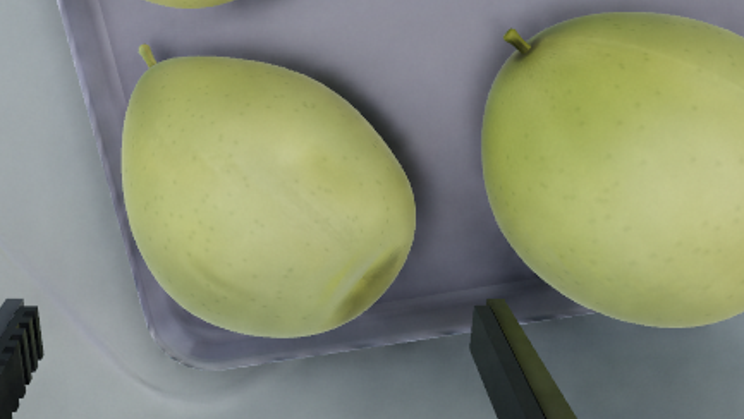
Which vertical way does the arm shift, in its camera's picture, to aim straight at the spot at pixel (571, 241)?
up
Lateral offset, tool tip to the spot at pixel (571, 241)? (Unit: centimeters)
right: 7.2 centimeters
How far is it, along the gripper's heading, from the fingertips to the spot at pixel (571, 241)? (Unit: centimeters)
1.6 centimeters
